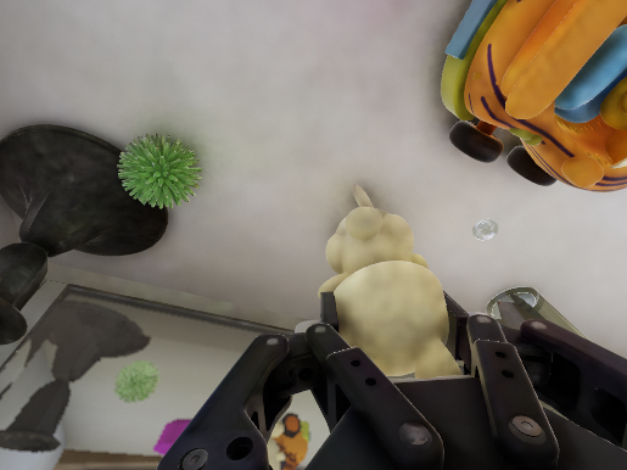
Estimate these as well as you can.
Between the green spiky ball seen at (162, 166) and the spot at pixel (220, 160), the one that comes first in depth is the green spiky ball seen at (162, 166).
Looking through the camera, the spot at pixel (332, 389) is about 9.4 centimetres away.
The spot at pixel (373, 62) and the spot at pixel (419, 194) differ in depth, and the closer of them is the spot at pixel (373, 62).
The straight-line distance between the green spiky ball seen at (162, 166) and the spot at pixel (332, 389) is 13.3 centimetres.
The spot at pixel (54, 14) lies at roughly 14.2 centimetres from the camera.
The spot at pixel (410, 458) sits 6.0 centimetres from the camera.
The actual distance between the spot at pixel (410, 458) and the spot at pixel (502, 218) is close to 20.2 centimetres.
